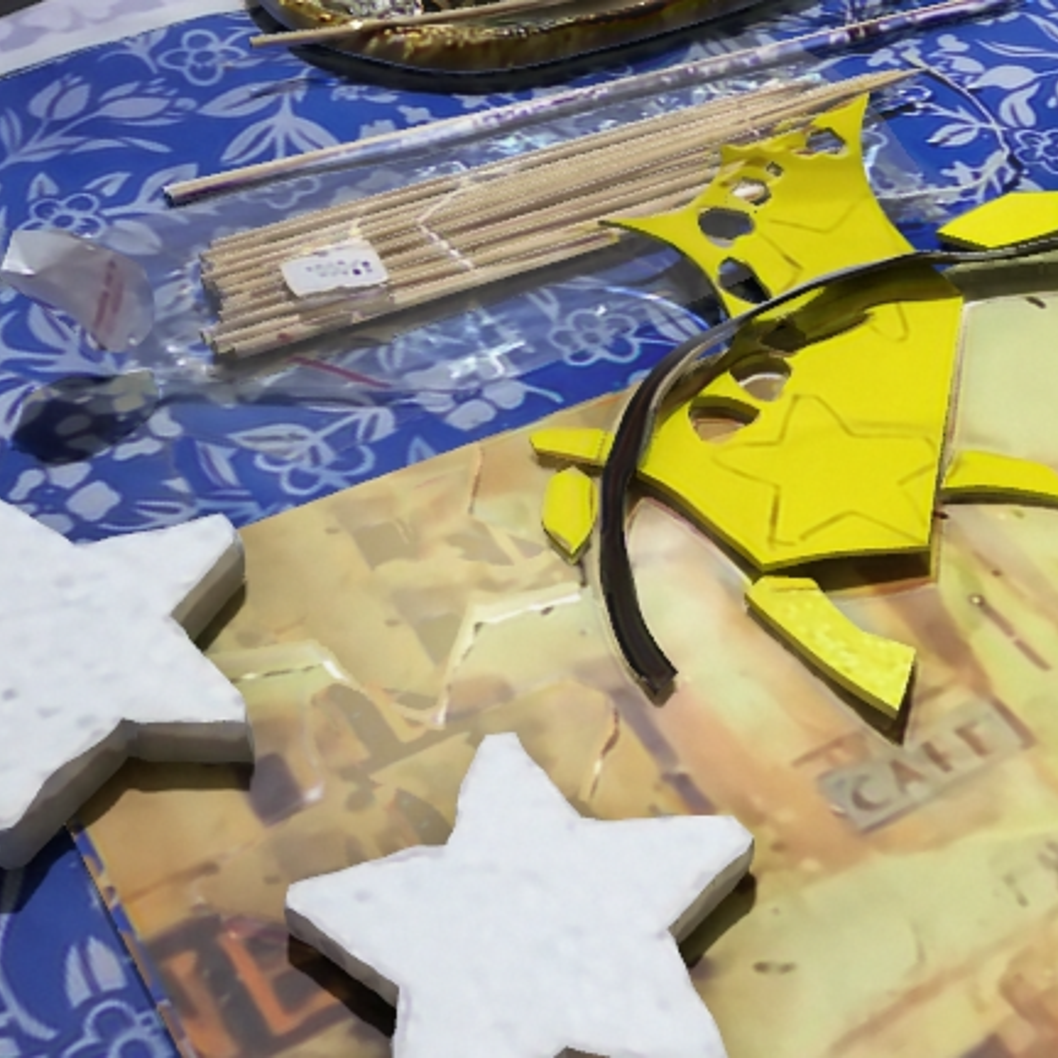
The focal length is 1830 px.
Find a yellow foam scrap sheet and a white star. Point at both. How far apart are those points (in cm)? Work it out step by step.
Yellow foam scrap sheet: at (885, 432), depth ≈ 40.1 cm
White star: at (508, 975), depth ≈ 29.5 cm
Offset in the image plane ≈ 11.5 cm
Depth offset = 40.1 − 29.5 = 10.6 cm
Straight-line distance = √(offset in the image plane² + depth offset²) = √(11.5² + 10.6²) = 15.6 cm
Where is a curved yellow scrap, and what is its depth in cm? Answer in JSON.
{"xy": [966, 478], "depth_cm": 39.4}
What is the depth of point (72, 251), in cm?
38.7
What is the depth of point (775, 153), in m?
0.465
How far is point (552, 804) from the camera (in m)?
0.319
